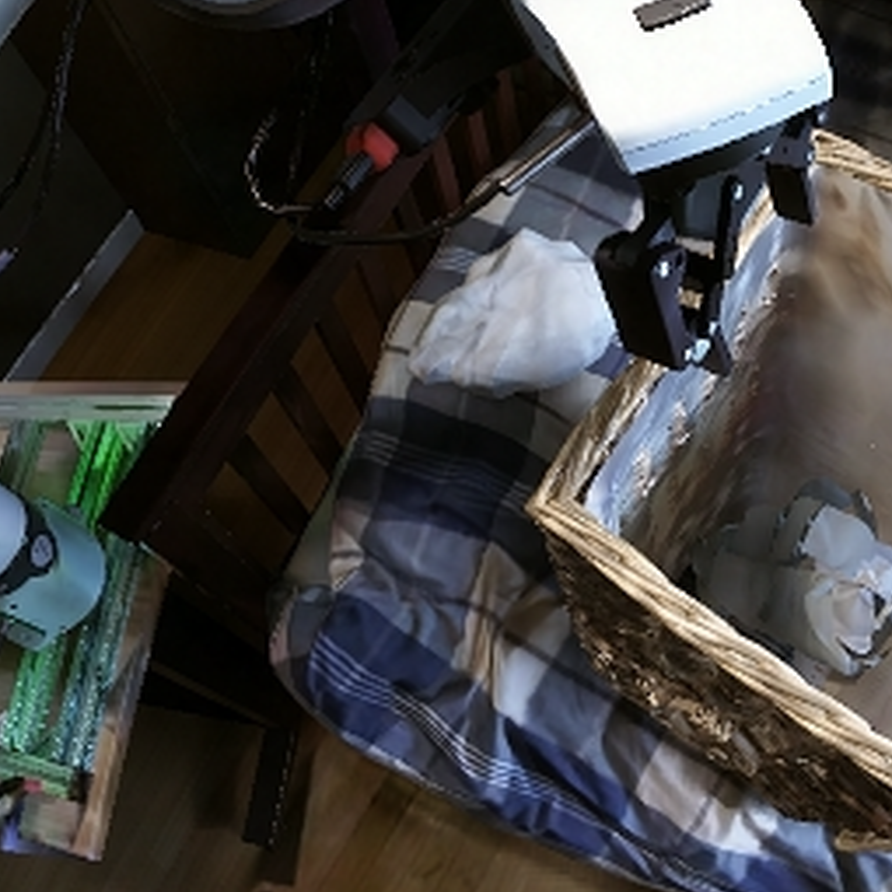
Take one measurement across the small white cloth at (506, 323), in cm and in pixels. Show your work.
True span ~ 17.2 cm
Endpoints: (465, 282), (564, 381)
Apparent span = sqrt((564 - 465)**2 + (381 - 282)**2) = 140 px
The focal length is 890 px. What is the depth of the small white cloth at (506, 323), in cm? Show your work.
Distance from the camera = focal length * true span / apparent span = 890 * 17.2 / 140 = 109.3 cm
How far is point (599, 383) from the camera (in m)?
1.067
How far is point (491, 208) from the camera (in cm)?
119.3
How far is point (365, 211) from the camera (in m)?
1.048
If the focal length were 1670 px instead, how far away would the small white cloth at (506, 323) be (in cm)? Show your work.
Distance from the camera = focal length * true span / apparent span = 1670 * 17.2 / 140 = 205.2 cm
